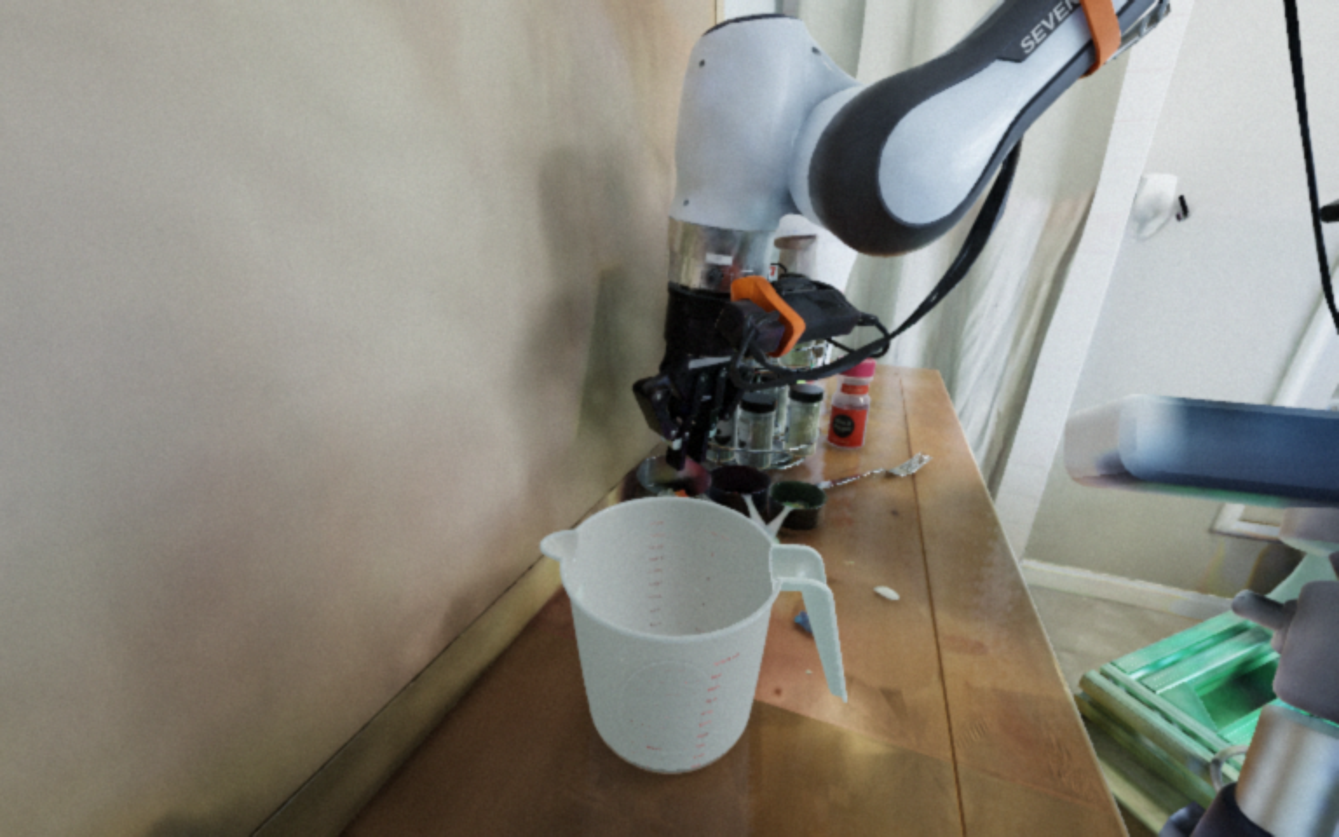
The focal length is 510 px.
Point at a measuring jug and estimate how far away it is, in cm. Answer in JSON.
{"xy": [679, 571], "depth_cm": 37.5}
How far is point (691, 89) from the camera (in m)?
0.35
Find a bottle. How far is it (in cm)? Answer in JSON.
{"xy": [801, 414], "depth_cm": 65.8}
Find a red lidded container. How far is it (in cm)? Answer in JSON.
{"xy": [848, 391], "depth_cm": 71.4}
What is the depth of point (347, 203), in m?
0.25
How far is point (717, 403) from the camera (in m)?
0.48
